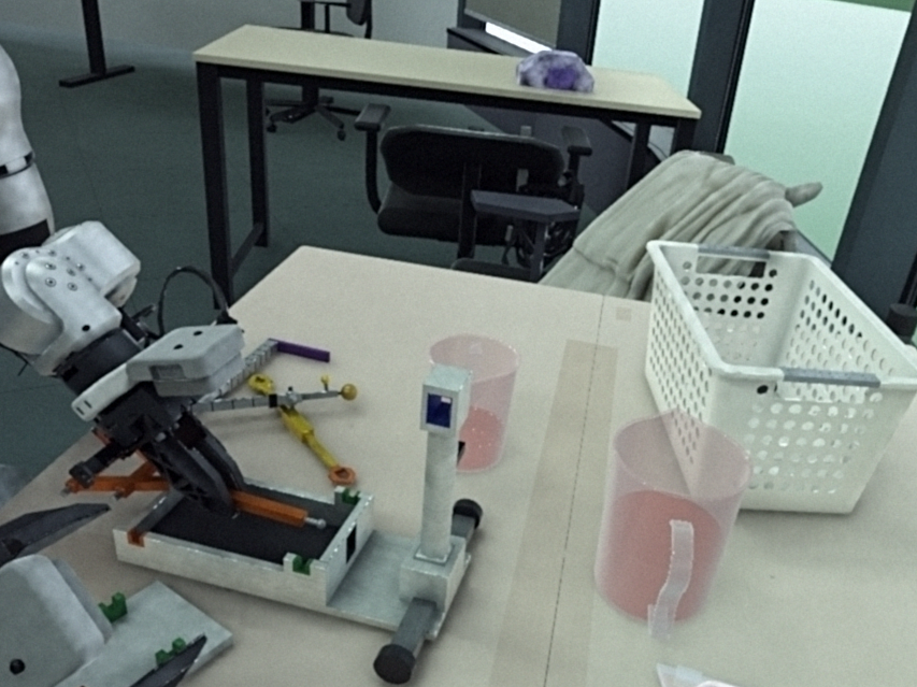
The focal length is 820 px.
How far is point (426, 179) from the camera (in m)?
2.113
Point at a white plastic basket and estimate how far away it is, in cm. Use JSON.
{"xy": [790, 484], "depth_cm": 67.5}
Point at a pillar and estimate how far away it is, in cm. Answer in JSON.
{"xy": [441, 464], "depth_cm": 49.6}
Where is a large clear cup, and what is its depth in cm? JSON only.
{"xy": [683, 489], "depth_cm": 60.4}
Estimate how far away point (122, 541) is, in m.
0.539
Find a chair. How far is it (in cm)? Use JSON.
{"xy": [490, 202], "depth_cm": 176.8}
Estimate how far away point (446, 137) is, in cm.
191.0
